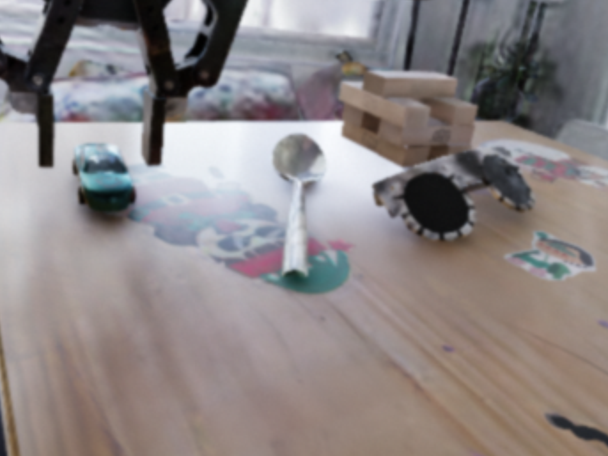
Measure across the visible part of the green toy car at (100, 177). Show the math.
Real size ≈ 2.6 cm
Endpoints: (77, 177), (130, 177)
Apparent size = 130 - 77 = 53 px
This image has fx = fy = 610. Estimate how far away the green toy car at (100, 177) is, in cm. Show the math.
Depth = focal length · real size / apparent size = 610 · 2.6 / 53 = 29.9 cm
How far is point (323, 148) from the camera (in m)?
0.46
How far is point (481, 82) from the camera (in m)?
2.04
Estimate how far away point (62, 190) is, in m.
0.32
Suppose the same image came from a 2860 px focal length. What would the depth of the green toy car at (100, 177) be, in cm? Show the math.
Depth = focal length · real size / apparent size = 2860 · 2.6 / 53 = 140.3 cm
